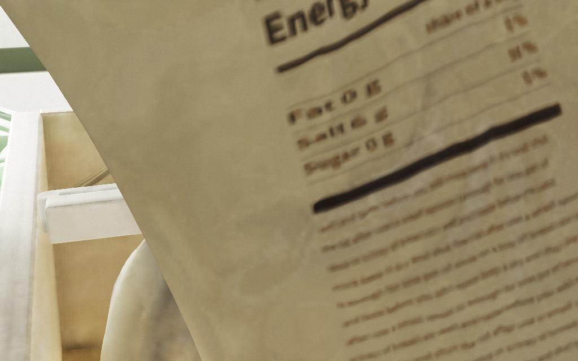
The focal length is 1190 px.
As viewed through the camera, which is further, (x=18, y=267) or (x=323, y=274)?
(x=18, y=267)

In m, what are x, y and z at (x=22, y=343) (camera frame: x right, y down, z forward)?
(-0.051, 0.031, 0.229)

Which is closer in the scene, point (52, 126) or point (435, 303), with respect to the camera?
point (435, 303)

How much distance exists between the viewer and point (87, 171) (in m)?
0.415

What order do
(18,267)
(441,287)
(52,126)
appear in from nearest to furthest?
(441,287)
(18,267)
(52,126)

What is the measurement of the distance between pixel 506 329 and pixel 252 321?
0.049 metres

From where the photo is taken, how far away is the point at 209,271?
234mm

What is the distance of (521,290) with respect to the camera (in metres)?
0.228

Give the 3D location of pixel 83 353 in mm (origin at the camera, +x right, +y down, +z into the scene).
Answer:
(-74, 62, 428)

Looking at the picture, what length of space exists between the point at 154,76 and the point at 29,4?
0.027 meters

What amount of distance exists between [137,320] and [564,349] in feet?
0.376

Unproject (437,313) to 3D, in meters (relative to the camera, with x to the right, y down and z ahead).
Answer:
(0.028, 0.026, 0.228)

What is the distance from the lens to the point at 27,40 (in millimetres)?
222

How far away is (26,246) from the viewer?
28.1 centimetres

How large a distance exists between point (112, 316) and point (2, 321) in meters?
0.067

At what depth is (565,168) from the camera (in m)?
0.233

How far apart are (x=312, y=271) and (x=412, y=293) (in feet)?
0.065

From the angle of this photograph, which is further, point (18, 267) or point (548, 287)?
point (18, 267)

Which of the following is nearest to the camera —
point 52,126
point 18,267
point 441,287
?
point 441,287

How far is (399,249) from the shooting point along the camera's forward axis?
0.750 ft

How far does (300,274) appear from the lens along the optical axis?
0.230m

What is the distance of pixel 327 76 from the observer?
0.234 metres
